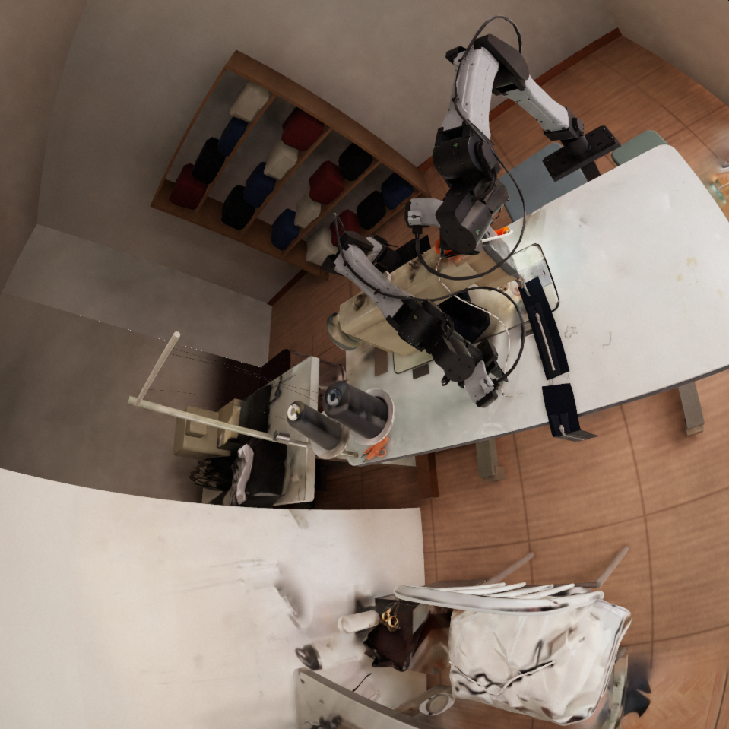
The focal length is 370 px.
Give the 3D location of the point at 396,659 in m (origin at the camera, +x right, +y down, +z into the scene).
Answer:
(0.137, 1.073, 1.047)

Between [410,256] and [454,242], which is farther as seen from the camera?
[410,256]

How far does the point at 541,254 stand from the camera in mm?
778

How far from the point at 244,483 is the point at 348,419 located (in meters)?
0.772

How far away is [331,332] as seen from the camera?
94.2cm

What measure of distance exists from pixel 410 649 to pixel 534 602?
834 millimetres

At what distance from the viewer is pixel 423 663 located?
3.386ft

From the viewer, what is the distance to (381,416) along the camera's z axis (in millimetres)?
781

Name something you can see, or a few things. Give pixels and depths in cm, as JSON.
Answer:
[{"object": "thread stand", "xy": [391, 407], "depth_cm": 79.7}, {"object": "white metal chair", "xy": [475, 596], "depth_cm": 56.4}, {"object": "dark grey thread cone", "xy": [348, 400], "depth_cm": 71.0}]

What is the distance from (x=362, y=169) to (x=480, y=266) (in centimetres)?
190.1

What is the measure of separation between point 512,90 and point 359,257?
17.91 inches

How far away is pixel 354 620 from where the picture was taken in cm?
109.9

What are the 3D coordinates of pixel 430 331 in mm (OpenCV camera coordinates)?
(126, -62, 697)

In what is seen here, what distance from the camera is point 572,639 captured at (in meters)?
0.646

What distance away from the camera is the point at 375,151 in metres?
2.113

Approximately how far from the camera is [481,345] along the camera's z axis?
744 millimetres

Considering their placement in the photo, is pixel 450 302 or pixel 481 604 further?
pixel 450 302

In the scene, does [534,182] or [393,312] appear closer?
[393,312]
